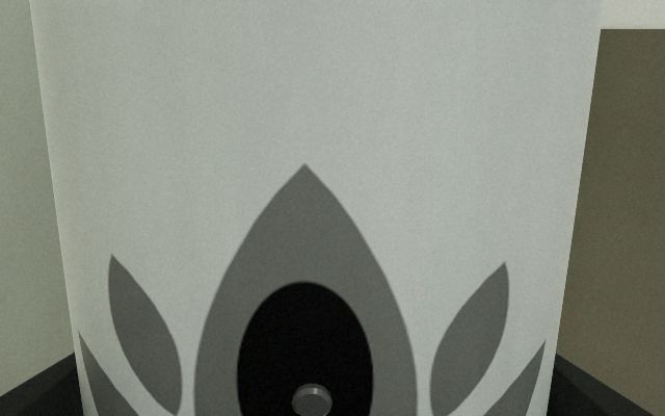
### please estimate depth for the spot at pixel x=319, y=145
The camera is 5.8 cm from the spot at pixel x=319, y=145.

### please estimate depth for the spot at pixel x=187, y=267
The camera is 6.3 cm from the spot at pixel x=187, y=267.

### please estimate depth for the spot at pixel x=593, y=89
The camera is 13.7 cm from the spot at pixel x=593, y=89.

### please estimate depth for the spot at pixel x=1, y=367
The camera is 15.8 cm from the spot at pixel x=1, y=367.

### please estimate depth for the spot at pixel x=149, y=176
The camera is 6.2 cm from the spot at pixel x=149, y=176.

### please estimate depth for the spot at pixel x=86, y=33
The camera is 6.1 cm from the spot at pixel x=86, y=33.

